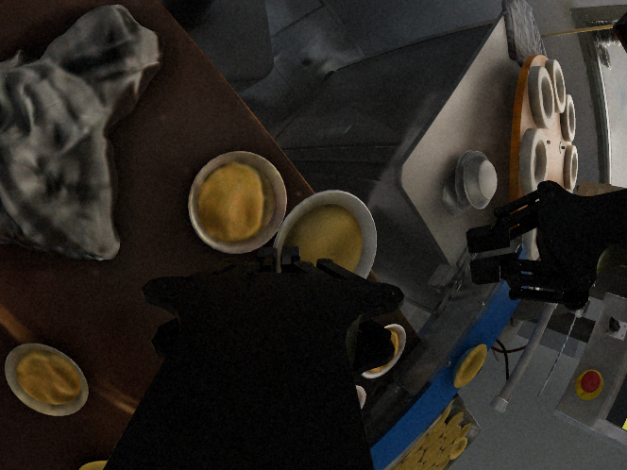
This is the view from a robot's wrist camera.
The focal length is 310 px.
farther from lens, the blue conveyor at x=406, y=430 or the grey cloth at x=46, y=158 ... The blue conveyor.
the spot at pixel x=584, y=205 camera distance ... 6 inches.
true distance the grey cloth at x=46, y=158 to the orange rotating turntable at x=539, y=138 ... 22 inches.
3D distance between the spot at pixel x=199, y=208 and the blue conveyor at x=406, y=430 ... 16 inches.
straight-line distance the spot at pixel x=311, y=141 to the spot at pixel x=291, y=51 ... 24 inches.
